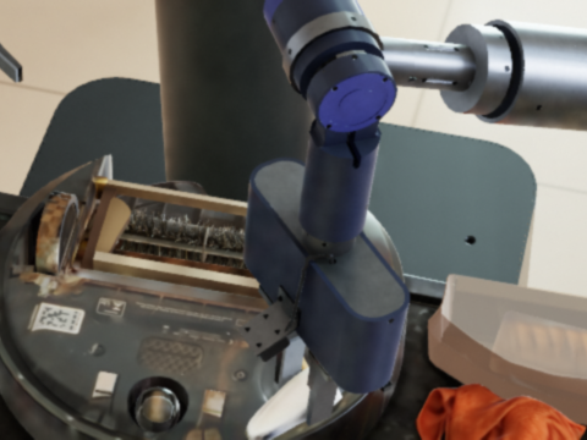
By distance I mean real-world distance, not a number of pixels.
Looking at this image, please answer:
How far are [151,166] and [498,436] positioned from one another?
0.986m

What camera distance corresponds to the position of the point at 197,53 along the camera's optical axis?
8.336 feet

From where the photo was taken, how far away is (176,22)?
8.296ft

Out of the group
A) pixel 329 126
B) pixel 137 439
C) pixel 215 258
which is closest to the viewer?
pixel 329 126

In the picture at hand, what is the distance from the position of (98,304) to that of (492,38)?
521 millimetres

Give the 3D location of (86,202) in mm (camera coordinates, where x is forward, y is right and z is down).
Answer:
(2258, -175, -15)

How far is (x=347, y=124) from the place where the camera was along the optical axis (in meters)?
1.753

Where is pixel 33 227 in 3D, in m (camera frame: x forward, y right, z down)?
(2.256, -0.219, 0.007)

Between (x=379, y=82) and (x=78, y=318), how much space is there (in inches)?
20.92

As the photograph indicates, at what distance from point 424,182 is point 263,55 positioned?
552 mm

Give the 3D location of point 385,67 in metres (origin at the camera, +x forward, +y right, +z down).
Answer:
(1.736, 0.060, -0.099)

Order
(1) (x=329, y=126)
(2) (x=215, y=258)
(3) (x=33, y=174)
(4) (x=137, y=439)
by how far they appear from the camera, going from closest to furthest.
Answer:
(1) (x=329, y=126), (4) (x=137, y=439), (2) (x=215, y=258), (3) (x=33, y=174)

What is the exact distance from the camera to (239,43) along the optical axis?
2518mm

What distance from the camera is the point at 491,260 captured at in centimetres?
297.4

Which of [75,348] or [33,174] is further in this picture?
[33,174]

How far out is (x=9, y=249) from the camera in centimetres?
222.7

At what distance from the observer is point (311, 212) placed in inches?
71.07

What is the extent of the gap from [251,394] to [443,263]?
0.864 metres

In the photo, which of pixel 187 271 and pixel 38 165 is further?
pixel 38 165

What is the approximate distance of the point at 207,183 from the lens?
2685 millimetres

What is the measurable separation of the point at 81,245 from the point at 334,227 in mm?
483

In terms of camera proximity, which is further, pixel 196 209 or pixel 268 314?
pixel 196 209

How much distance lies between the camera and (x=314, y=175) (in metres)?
1.780
